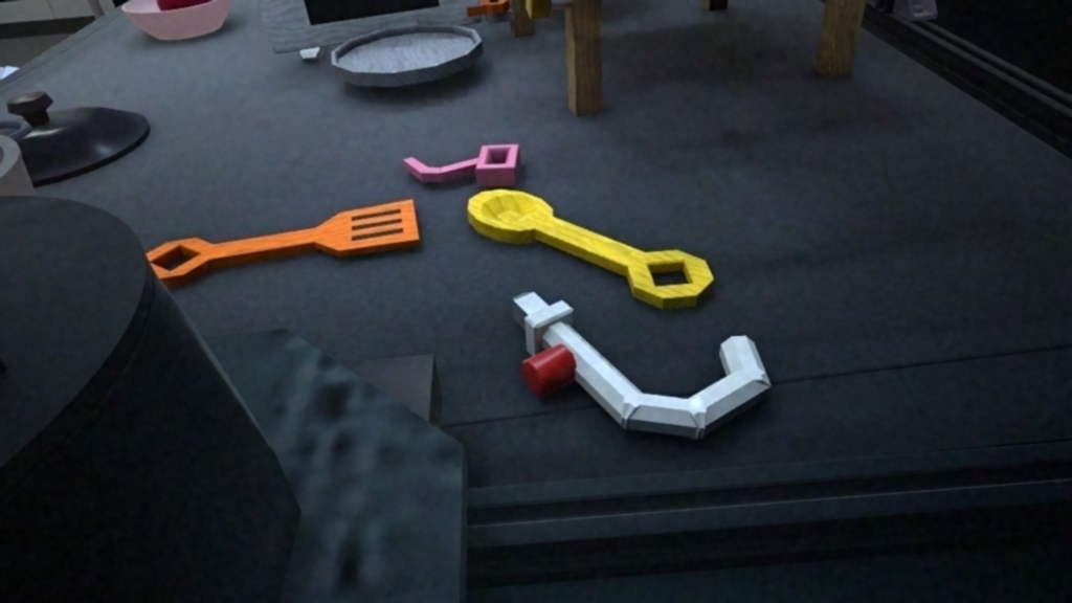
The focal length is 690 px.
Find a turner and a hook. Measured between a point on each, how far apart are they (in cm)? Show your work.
Turner: at (375, 225), depth: about 34.3 cm
Hook: at (495, 160), depth: about 39.7 cm
Difference in the image plane: about 7.1 cm
Depth difference = 39.7 - 34.3 = 5.4 cm
Total distance = sqrt(difference in the image plane^2 + depth difference^2) = sqrt(7.1^2 + 5.4^2) = 8.9 cm
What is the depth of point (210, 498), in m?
0.124
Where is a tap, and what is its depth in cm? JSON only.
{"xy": [743, 377], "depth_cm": 23.2}
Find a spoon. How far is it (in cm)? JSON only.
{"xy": [495, 215], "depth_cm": 34.7}
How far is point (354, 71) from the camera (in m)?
0.484
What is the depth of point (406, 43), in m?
0.547
